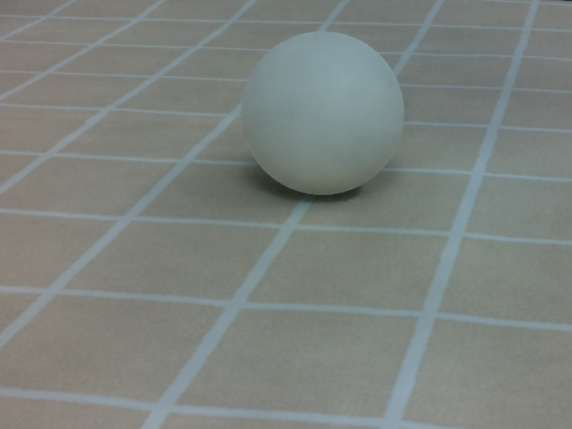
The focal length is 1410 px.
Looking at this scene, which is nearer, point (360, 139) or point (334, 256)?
point (334, 256)

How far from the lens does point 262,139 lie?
336 millimetres

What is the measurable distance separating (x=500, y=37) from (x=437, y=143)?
0.487ft

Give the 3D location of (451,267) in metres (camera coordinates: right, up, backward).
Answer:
(0.035, -0.011, -0.301)

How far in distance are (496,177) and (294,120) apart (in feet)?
0.206

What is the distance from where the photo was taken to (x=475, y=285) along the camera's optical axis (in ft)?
0.956

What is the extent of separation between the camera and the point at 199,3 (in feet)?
1.960

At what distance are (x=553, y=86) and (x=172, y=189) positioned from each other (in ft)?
0.511

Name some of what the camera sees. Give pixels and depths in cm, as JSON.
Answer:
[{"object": "white table tennis ball", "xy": [315, 143], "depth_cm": 33.0}]

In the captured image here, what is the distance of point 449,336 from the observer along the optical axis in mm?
267

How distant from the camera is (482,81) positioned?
0.464 meters

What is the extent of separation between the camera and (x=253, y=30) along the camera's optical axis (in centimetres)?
55.2

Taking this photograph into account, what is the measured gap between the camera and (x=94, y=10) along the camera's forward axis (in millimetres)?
593

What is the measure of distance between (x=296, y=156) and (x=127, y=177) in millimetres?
58

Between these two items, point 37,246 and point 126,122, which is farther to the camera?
point 126,122

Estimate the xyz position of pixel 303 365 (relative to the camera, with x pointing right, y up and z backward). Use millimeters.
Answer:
(3, -27, -256)

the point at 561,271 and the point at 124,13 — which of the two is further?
the point at 124,13

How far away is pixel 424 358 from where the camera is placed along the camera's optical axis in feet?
0.842
